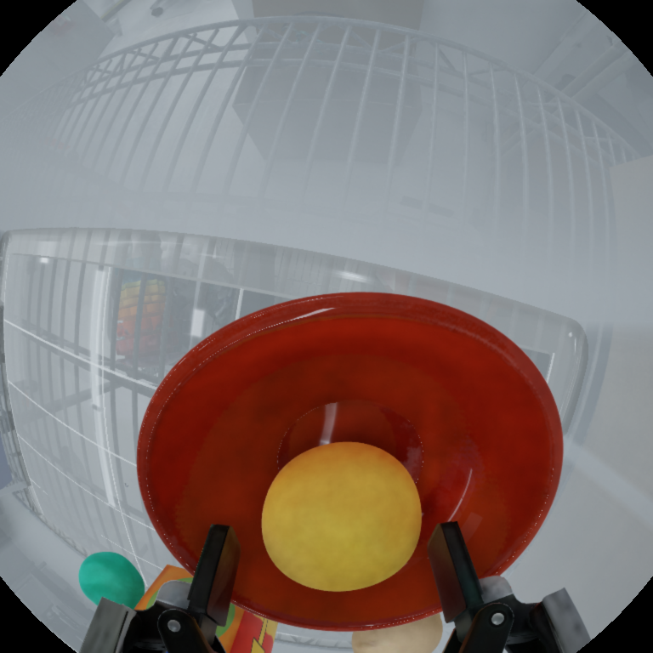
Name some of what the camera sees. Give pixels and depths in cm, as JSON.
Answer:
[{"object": "yellow-orange oval ball", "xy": [345, 536], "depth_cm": 6.8}]

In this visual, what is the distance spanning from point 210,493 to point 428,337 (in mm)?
114

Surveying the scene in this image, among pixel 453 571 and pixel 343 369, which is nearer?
pixel 453 571

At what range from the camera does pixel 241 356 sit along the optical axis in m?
0.082

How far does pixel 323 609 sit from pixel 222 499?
78 millimetres

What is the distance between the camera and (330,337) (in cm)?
9.1

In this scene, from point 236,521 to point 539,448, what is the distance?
0.136 metres

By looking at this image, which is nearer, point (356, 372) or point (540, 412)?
point (540, 412)

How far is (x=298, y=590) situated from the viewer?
0.099 metres

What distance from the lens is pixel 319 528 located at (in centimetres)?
6.9

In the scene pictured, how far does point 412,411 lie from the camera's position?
4.66 inches

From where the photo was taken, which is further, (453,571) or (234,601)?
(234,601)

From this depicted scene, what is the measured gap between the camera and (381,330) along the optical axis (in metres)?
0.083

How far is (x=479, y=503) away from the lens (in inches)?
3.99

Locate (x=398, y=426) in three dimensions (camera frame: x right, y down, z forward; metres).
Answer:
(0.033, 0.046, 0.121)

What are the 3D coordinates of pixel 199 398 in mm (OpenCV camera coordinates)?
(-43, 24, 87)

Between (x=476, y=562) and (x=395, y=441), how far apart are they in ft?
0.250

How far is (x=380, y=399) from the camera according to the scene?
12.0 centimetres
